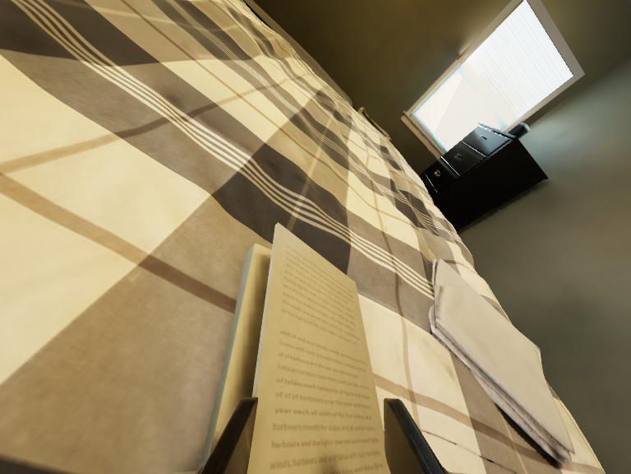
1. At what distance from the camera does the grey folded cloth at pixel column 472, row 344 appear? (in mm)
272
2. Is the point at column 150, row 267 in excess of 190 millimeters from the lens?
No
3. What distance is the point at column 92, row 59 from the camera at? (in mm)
206
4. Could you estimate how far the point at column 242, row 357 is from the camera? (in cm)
11.2
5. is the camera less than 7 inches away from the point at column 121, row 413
Yes
